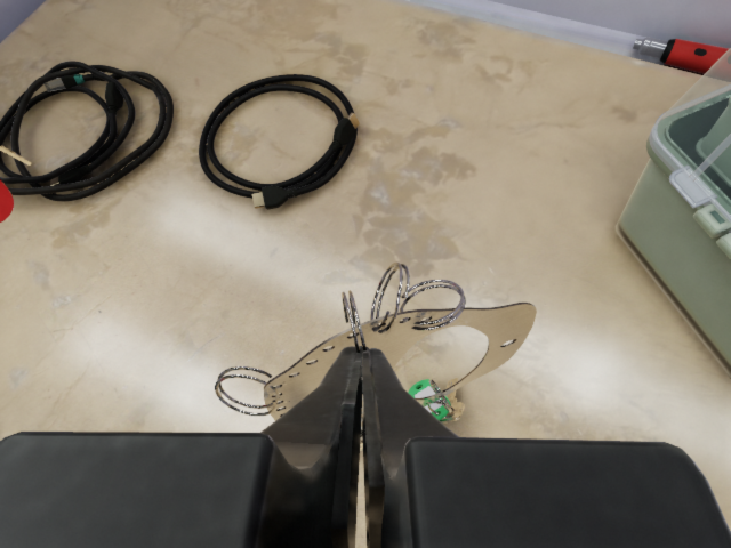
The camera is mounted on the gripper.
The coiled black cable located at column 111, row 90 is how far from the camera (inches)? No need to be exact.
20 inches.
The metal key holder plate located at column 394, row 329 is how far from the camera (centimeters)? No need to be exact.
16 centimeters.
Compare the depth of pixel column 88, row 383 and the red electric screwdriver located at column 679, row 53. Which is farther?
The red electric screwdriver located at column 679, row 53.
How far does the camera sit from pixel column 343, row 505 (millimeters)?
81 millimeters.
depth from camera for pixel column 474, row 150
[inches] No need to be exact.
18 inches.
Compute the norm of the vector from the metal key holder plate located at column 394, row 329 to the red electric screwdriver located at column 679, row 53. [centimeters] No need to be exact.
47 centimeters.
